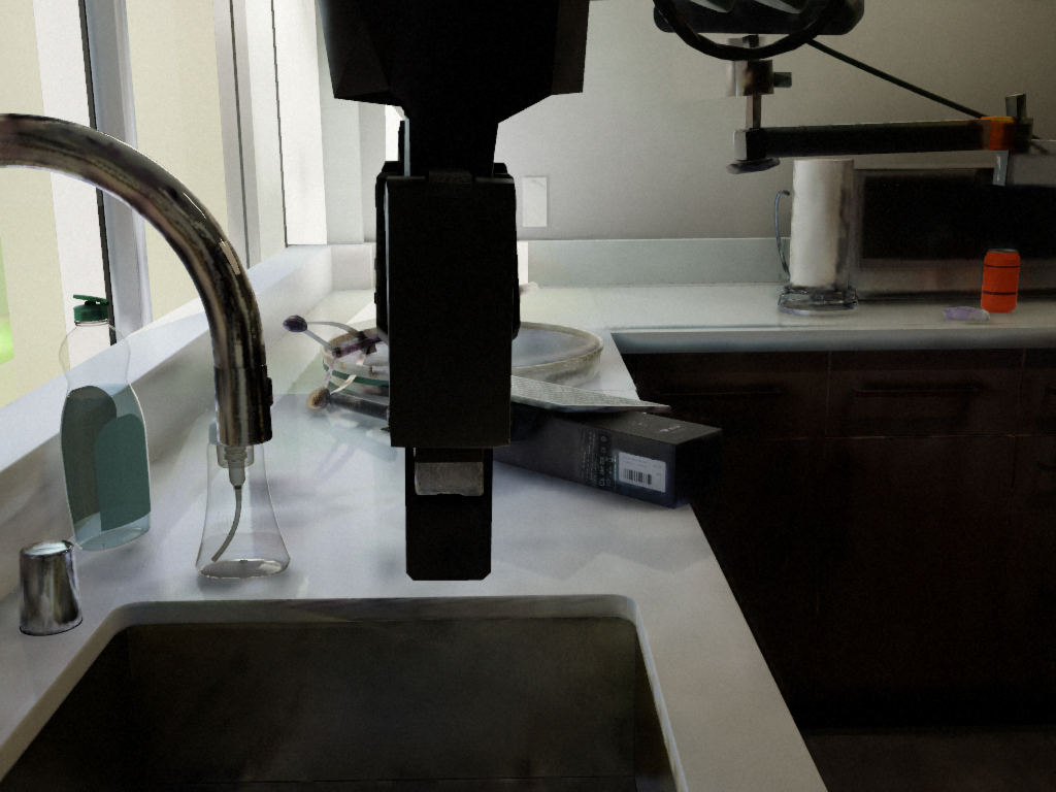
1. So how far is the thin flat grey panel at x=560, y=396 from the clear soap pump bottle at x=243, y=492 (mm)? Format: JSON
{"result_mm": 417}
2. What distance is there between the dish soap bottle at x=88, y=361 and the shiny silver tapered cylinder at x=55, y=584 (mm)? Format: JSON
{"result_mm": 222}
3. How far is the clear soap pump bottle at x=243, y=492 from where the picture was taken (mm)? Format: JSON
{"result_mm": 967}
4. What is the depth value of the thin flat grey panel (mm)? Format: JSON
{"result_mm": 1272}
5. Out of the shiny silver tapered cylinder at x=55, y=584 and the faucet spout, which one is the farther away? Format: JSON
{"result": "shiny silver tapered cylinder"}
